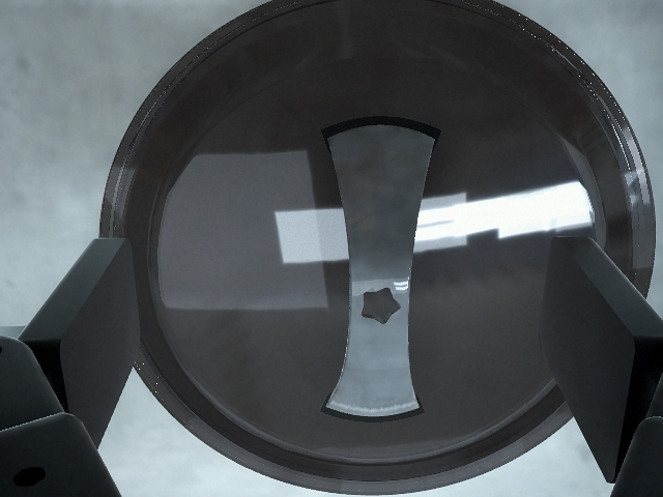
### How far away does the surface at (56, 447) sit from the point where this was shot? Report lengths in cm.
Looks like 6 cm.

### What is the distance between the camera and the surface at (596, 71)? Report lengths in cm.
I'd estimate 15 cm.

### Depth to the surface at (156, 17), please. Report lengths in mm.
Approximately 145 mm.

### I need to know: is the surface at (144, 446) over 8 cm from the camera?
yes

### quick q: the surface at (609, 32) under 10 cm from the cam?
no

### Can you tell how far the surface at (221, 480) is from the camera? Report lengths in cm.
The depth is 18 cm.

